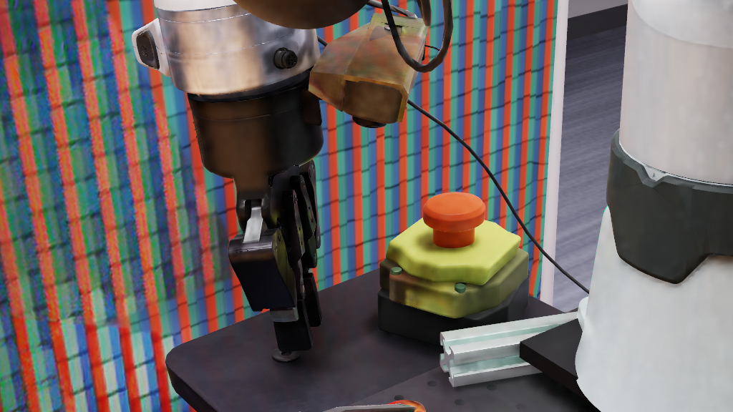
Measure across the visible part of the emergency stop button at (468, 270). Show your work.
Physical size ≈ 10.3 cm
Opposite edges: (379, 270), (529, 270)
Size in pixels = 529 − 379 = 150 px
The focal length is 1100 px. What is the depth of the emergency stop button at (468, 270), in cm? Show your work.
Distance from the camera = focal length × physical size / size in pixels = 1100 × 10.3 / 150 = 75.5 cm
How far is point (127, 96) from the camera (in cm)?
120.3
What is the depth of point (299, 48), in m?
0.618
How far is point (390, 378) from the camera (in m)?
0.699
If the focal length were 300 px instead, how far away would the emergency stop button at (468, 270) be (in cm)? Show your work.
Distance from the camera = focal length × physical size / size in pixels = 300 × 10.3 / 150 = 20.6 cm
